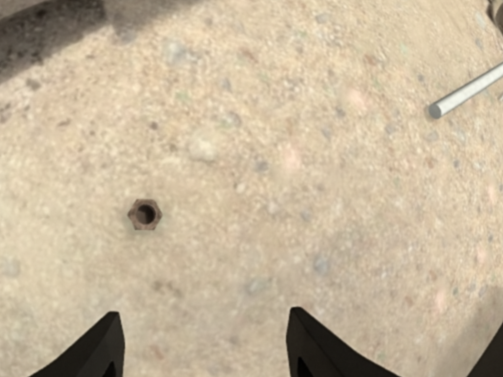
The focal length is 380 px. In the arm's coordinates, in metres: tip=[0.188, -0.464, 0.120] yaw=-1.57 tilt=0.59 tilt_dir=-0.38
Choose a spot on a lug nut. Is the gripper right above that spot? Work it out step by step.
Lug nut: pixel (138, 217)
Where the gripper would land: (151, 277)
Offset right in the picture ~ -0.008 m
Offset up in the picture ~ 0.038 m
Picture right, in the arm's axes = (cos(yaw), sin(yaw)) = (cos(-1.57), sin(-1.57)) = (0.001, -1.000)
Picture up, in the arm's axes = (-sin(yaw), cos(yaw)) = (1.000, 0.001)
Move = offset right * picture right + offset up * picture up = -0.008 * (0.001, -1.000) + 0.038 * (1.000, 0.001) = (0.038, 0.008) m
Goal = tip + move = (0.188, -0.464) + (0.038, 0.008) = (0.226, -0.456) m
Length of the move = sqrt(0.038**2 + 0.008**2) = 0.039 m
Lined up (within 0.02 m)? 0.039 >= 0.02, so no
